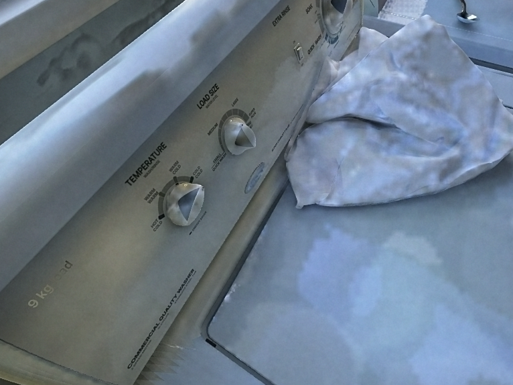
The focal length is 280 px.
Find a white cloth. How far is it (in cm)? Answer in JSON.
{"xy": [372, 102], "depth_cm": 35.9}
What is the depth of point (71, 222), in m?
0.20
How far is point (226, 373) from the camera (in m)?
0.27
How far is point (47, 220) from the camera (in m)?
0.19
